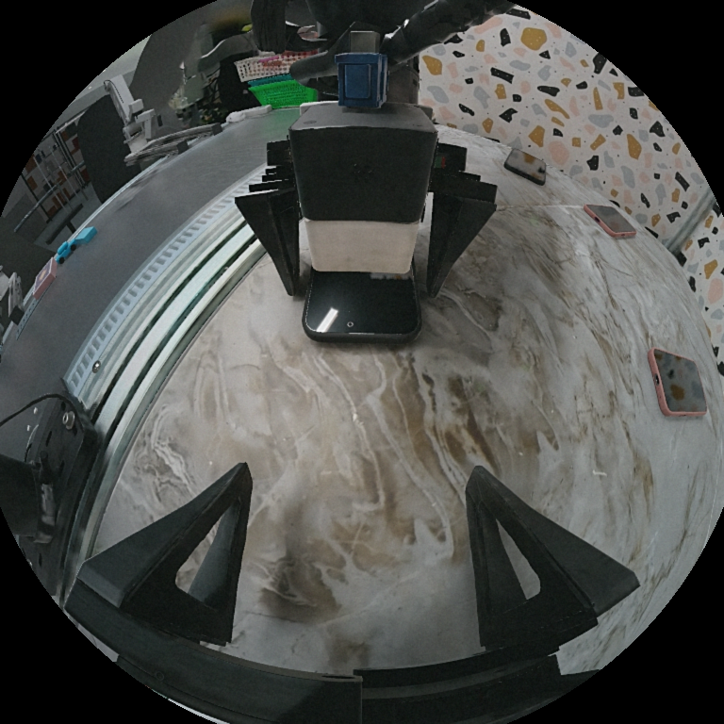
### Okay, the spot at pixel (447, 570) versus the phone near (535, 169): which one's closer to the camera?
the spot at pixel (447, 570)

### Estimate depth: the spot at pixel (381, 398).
around 154mm

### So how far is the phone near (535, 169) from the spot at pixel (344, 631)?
around 617mm

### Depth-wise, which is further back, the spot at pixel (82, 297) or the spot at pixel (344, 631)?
the spot at pixel (82, 297)

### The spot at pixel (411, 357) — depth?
around 165mm

